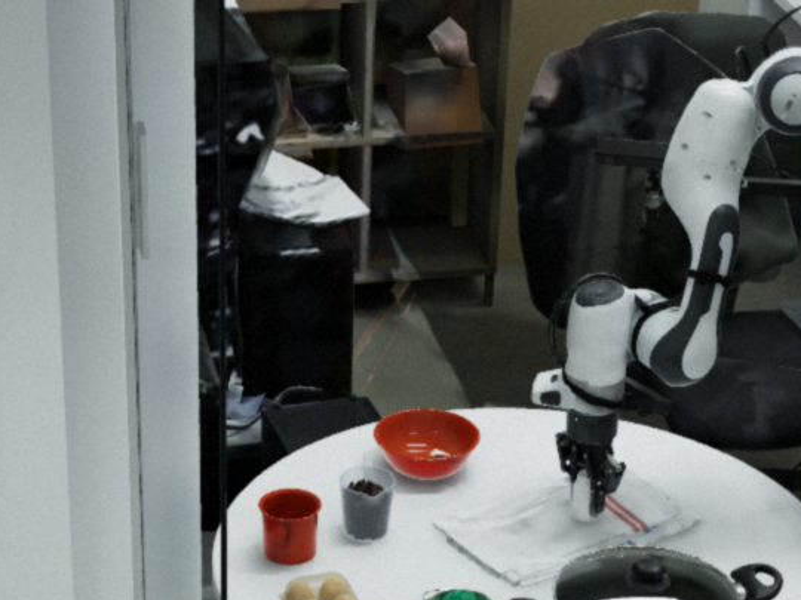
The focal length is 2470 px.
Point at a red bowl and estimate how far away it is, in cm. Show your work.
Position in the image: (432, 427)
Edges: (378, 444), (477, 444)
Size in pixels = 477 - 378 = 99 px
Real size ≈ 14.9 cm
Distance from the camera = focal length * real size / size in pixels = 2470 * 14.9 / 99 = 371.7 cm
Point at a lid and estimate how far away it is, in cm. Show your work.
Position in the image: (629, 588)
Edges: (553, 597), (738, 597)
Size in pixels = 738 - 553 = 185 px
Real size ≈ 24.3 cm
Distance from the camera = focal length * real size / size in pixels = 2470 * 24.3 / 185 = 324.4 cm
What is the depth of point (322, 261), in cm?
493.1
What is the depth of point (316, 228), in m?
5.012
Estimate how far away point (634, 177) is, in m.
4.619
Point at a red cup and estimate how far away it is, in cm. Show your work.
Position in the image: (297, 531)
Edges: (289, 488), (289, 565)
Size in pixels = 565 - 488 = 77 px
Real size ≈ 11.4 cm
Distance from the camera = focal length * real size / size in pixels = 2470 * 11.4 / 77 = 365.7 cm
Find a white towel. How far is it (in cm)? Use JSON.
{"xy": [531, 574], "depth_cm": 349.5}
